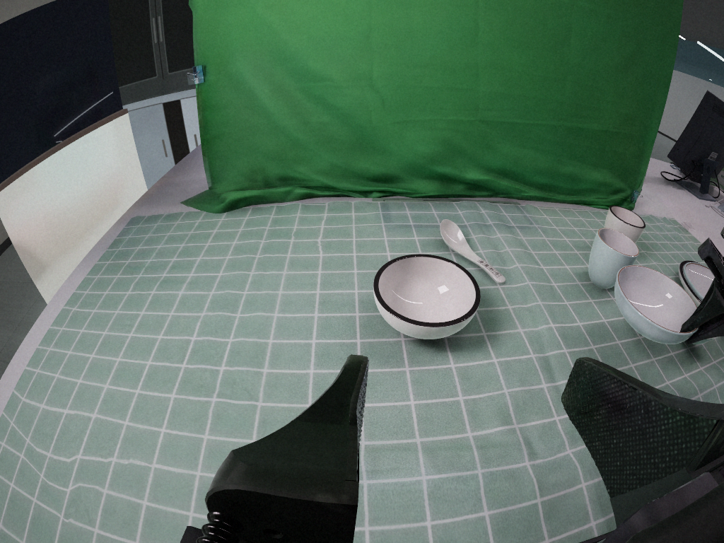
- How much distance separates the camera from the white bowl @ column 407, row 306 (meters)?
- 0.373 meters or so.
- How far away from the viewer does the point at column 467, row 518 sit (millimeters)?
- I'd estimate 199 millimeters.
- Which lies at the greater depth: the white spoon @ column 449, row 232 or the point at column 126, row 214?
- It's the point at column 126, row 214.
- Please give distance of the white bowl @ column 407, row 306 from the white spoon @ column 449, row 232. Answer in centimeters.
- 17.1 centimeters or so.
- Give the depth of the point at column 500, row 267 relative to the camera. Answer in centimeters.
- Looks like 44.3 centimeters.
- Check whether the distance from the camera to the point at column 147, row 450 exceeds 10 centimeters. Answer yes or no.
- Yes.
